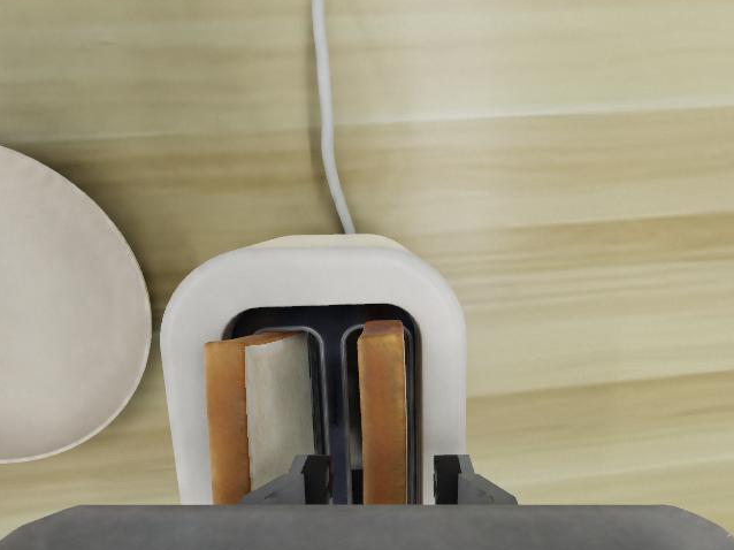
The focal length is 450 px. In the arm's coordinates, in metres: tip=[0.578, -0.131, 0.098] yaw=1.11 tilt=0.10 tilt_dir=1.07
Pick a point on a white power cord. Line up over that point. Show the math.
White power cord: pixel (326, 150)
Where the gripper would land: (374, 387)
Offset right in the image ≈ -0.026 m
Offset up in the image ≈ 0.144 m
Image right, in the arm's axes = (cos(yaw), sin(yaw)) = (cos(1.11), sin(1.11)) = (0.445, 0.896)
Image up, in the arm's axes = (-sin(yaw), cos(yaw)) = (-0.896, 0.445)
Move = offset right * image right + offset up * image up = -0.026 * (0.445, 0.896) + 0.144 * (-0.896, 0.445) = (-0.141, 0.041) m
New position = tip + move = (0.578, -0.131) + (-0.141, 0.041) = (0.437, -0.090) m
Distance to move = sqrt((-0.141)^2 + 0.041^2) = 0.147 m
Lined up to begin with (within 0.02 m)? 0.147 >= 0.02, so no
